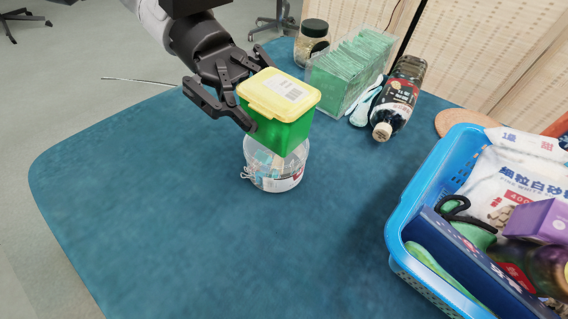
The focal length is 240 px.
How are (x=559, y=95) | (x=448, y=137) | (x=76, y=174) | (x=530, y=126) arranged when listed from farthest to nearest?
1. (x=530, y=126)
2. (x=559, y=95)
3. (x=76, y=174)
4. (x=448, y=137)

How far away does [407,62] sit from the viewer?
54.0 cm

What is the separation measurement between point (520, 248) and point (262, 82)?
345 mm

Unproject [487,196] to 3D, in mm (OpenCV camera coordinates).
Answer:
(275, 50, 326)

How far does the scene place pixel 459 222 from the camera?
1.021 feet

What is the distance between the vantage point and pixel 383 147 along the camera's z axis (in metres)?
0.464

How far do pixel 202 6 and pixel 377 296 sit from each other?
412 millimetres

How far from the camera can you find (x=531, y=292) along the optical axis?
0.838 ft

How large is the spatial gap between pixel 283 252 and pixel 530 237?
27.7 centimetres

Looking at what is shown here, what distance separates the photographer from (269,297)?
0.295 metres

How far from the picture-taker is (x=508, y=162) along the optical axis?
332 millimetres

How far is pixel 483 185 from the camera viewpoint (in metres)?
0.332

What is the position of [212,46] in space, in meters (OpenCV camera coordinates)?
(-0.095, -0.150, 0.319)

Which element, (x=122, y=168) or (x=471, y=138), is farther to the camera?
(x=122, y=168)

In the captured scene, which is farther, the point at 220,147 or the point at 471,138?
the point at 220,147

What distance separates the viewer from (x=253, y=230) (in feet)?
1.140

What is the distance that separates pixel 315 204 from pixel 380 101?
23.5cm

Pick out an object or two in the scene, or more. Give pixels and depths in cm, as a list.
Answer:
- clear container (285, 179): 36.0 cm
- dark bottle (396, 112): 43.5 cm
